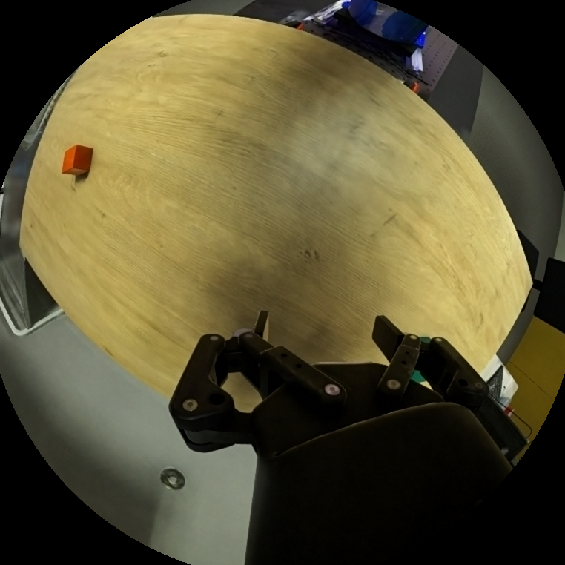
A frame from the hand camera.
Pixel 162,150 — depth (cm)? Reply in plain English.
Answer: Estimated at 18.8 cm.
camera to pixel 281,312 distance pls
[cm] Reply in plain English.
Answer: 24.6 cm from the camera.
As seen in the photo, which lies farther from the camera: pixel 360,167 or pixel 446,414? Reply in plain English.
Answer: Looks like pixel 360,167.
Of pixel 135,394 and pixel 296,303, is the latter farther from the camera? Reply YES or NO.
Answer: NO
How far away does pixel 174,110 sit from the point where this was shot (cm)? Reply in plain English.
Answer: 17.1 cm from the camera.
